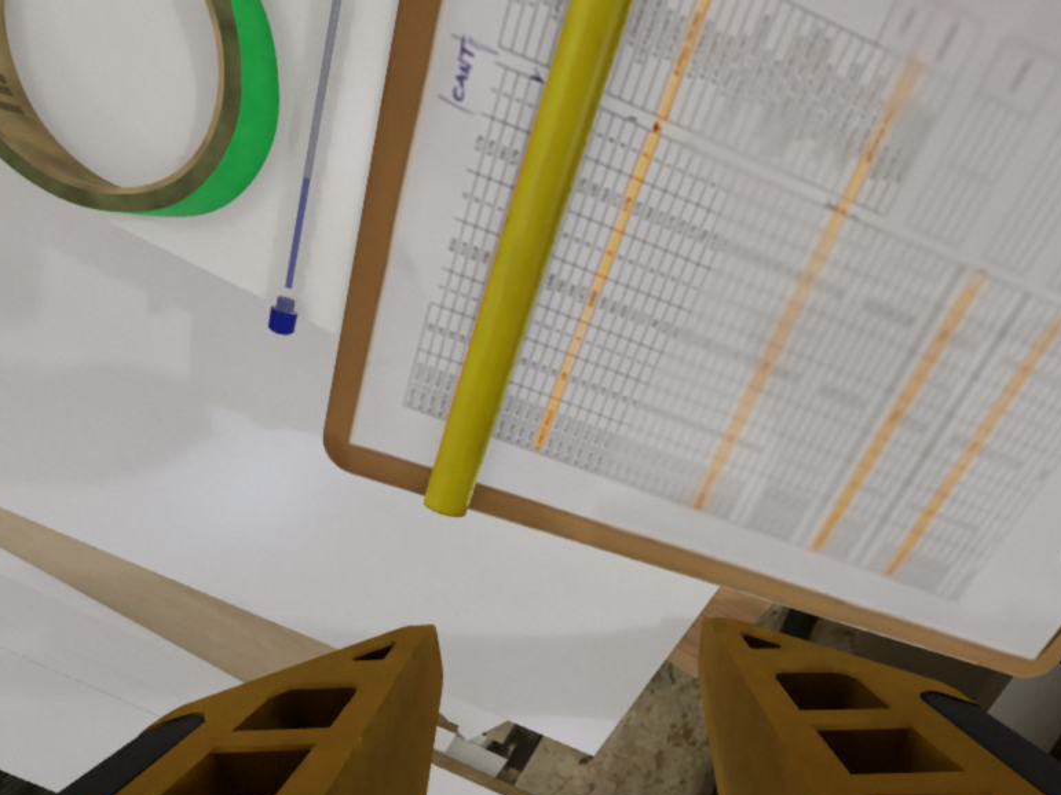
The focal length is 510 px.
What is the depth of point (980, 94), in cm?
15.4
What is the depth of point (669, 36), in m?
0.151
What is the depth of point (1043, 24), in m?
0.148
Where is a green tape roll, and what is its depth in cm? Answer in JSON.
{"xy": [29, 146], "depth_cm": 15.5}
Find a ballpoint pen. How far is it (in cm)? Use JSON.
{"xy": [326, 76], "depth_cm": 15.2}
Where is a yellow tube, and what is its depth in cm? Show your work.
Location: (569, 120)
Edges: (498, 245), (548, 261)
Size in the image = sqrt((548 - 498)^2 + (261 - 245)^2) = 52 px
Real size ≈ 1.7 cm
Depth = focal length * real size / size in the image = 510 * 1.7 / 52 = 16.7 cm
